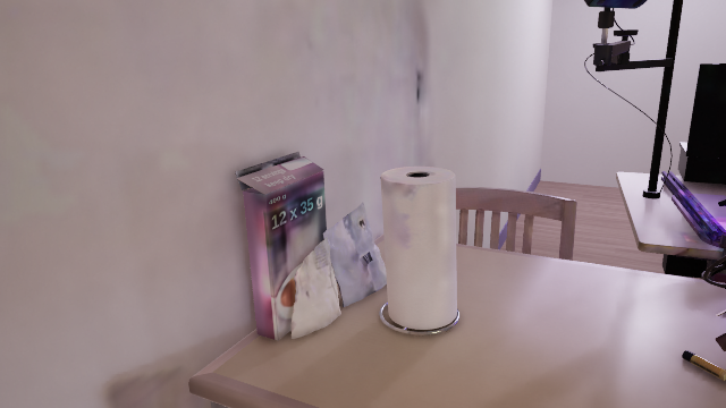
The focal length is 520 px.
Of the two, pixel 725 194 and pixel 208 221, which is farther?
pixel 725 194

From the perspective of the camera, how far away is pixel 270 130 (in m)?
0.975

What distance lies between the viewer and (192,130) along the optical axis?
0.792 meters

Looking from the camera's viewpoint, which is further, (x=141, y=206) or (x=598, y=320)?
(x=598, y=320)

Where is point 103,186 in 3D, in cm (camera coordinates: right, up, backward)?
(-33.3, 2.3, -66.2)

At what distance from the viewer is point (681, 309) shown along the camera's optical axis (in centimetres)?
100.5

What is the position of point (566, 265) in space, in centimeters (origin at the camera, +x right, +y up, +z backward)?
(48.2, -14.6, -122.0)

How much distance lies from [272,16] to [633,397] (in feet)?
2.844

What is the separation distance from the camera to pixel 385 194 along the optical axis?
2.967 ft

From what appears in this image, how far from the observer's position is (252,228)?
0.893 meters

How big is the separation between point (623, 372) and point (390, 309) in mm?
400

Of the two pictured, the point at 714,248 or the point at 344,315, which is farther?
the point at 714,248

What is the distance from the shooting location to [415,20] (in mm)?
1600

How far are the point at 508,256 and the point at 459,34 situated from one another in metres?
1.116

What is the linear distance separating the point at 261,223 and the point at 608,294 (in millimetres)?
731

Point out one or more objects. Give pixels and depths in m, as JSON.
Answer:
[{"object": "chair", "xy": [563, 209], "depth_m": 1.386}, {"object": "white bag", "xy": [306, 317], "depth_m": 0.947}, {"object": "paper towel roll", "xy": [432, 304], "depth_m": 0.929}, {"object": "crumpled bag", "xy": [348, 237], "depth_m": 1.068}, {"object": "yellow cylinder", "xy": [694, 359], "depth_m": 0.827}]

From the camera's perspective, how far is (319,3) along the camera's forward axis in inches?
42.73

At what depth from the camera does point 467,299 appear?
1.071m
